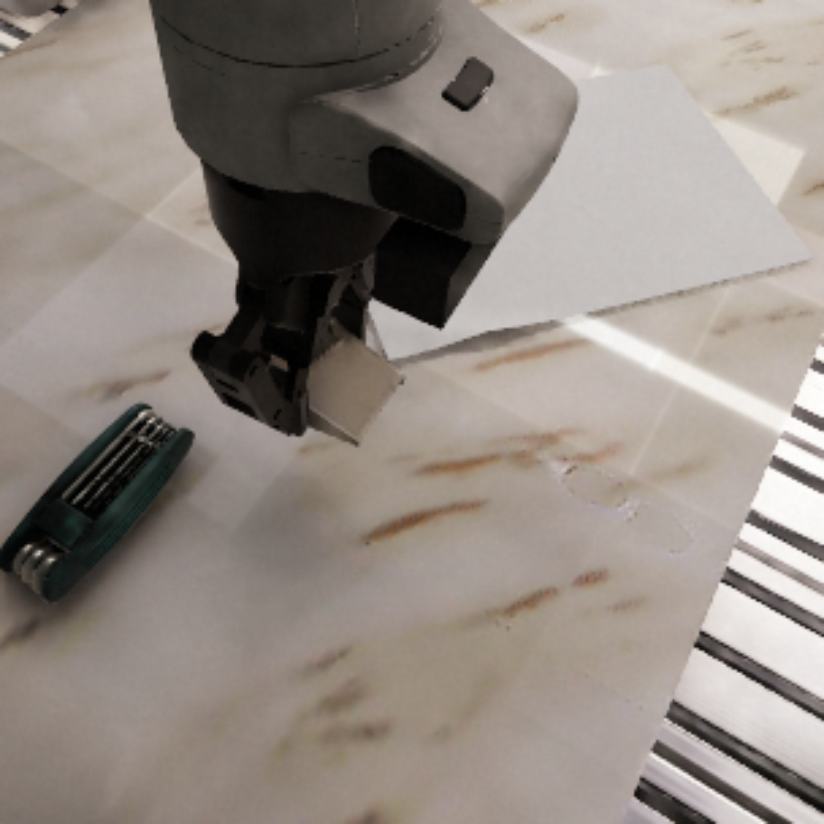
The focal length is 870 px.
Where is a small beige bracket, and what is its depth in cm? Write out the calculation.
Pixel: (345, 369)
Opposite edges: (313, 427), (370, 347)
Apparent size = √((370 - 313)² + (427 - 347)²) = 98 px
Physical size ≈ 5.0 cm
Depth = focal length × physical size / apparent size = 870 × 5.0 / 98 = 44.4 cm
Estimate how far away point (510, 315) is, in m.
0.54
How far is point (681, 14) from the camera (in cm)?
72.0
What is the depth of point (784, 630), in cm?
44.0
